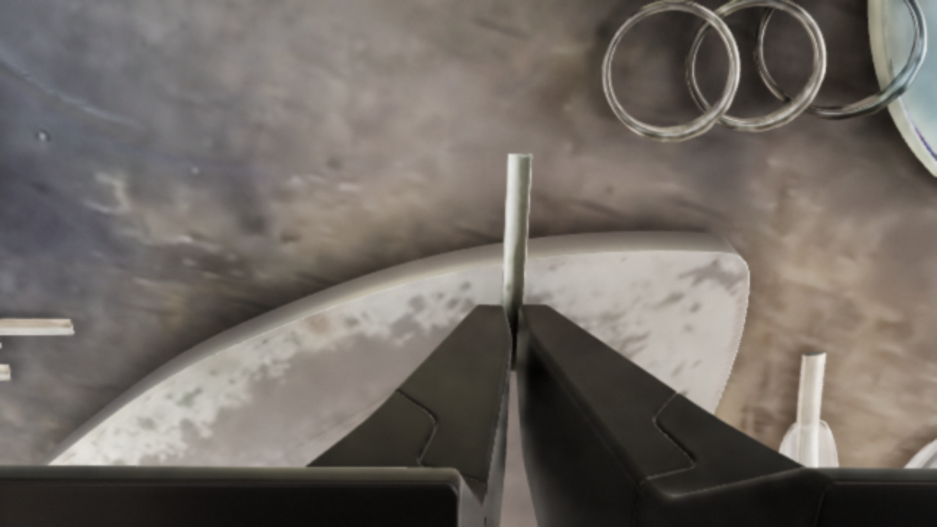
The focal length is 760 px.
In the end effector's own frame, reaching the thin silver ring at pixel (908, 70) takes a move of 65 mm to the right, 34 mm up and 24 mm forward.
The approach depth from the fingertips to the strip at pixel (30, 327) is about 32 mm.
With the gripper as reference, the strip at pixel (30, 327) sits to the left.
